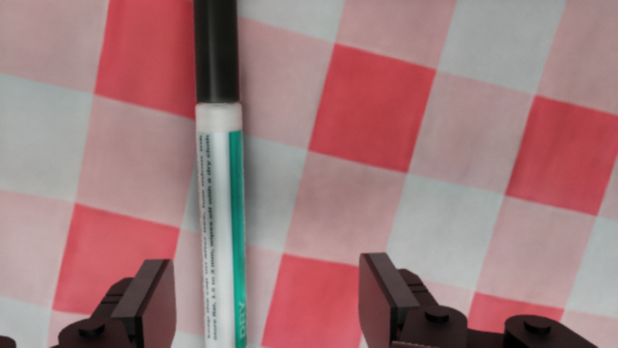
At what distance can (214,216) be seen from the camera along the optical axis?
0.652 feet

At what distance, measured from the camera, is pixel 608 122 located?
22.2 centimetres

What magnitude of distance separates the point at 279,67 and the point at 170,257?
0.083 metres

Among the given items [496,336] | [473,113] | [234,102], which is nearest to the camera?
[496,336]

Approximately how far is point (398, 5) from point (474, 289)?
0.385 ft

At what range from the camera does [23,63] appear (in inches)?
7.65

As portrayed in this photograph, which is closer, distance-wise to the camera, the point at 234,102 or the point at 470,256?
the point at 234,102

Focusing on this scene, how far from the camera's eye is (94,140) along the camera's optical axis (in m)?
0.206

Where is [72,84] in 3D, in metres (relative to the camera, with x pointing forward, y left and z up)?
(0.200, 0.084, 0.032)

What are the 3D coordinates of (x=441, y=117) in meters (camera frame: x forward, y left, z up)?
(0.214, -0.051, 0.022)

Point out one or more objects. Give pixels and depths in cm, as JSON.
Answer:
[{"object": "white marker", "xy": [232, 291], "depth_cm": 20.6}, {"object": "black marker cap", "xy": [216, 70], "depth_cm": 18.8}]

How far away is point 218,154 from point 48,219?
0.236 feet

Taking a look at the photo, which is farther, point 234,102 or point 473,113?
point 473,113

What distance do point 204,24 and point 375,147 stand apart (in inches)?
3.06

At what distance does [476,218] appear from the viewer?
22.6cm

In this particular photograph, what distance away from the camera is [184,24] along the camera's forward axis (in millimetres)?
196

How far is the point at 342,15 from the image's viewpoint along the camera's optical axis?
0.667ft

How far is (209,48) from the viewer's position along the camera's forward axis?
0.186m
